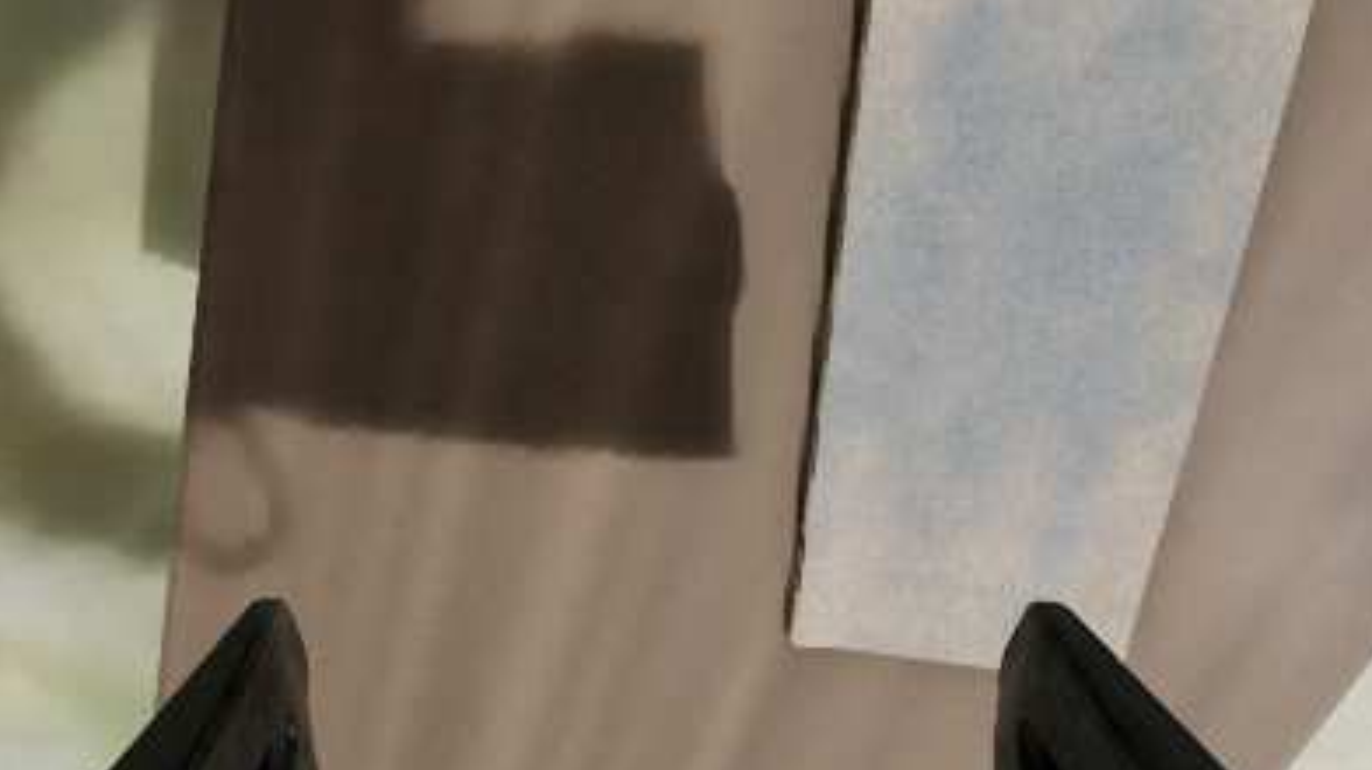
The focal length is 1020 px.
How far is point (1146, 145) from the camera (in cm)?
16.0
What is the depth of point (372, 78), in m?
0.180
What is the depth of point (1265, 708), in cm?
20.0
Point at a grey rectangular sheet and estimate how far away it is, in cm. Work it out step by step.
Position in the image: (1125, 75)
Endpoints: (844, 174), (1252, 223)
Apparent size = √((1252 - 844)² + (223 - 174)²) = 411 px
Physical size ≈ 6.4 cm
Depth = focal length × physical size / apparent size = 1020 × 6.4 / 411 = 15.9 cm
